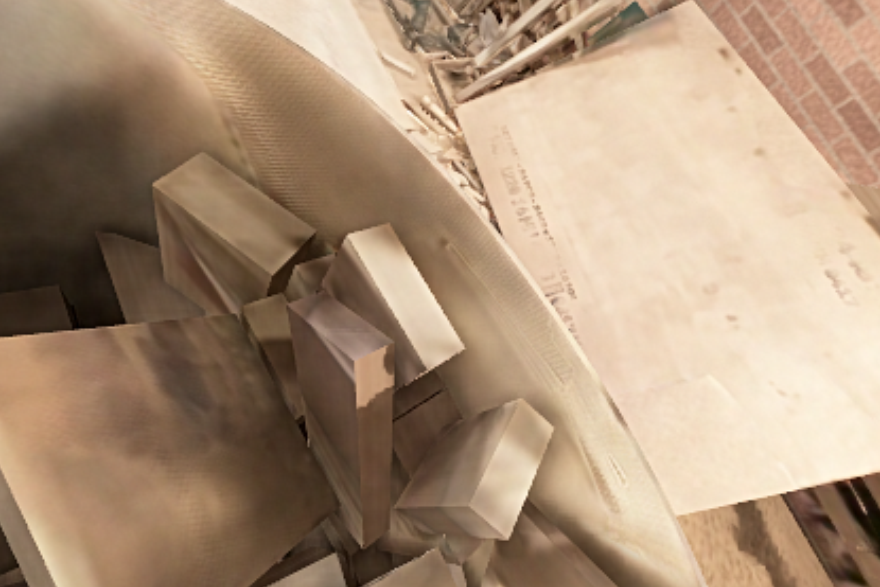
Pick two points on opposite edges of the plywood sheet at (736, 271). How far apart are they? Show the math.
Physical span ≈ 207.9 cm
Edge pixels: (595, 44), (863, 474)
Span in the image = sqrt((863 - 595)^2 + (474 - 44)^2) = 507 px
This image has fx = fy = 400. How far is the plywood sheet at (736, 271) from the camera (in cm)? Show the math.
Distance from the camera = focal length * physical span / span in the image = 400 * 207.9 / 507 = 164.0 cm
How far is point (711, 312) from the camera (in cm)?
151.1
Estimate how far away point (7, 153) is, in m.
0.184
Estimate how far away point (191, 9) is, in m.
0.141
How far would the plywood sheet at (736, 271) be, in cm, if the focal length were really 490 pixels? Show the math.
Distance from the camera = focal length * physical span / span in the image = 490 * 207.9 / 507 = 200.9 cm
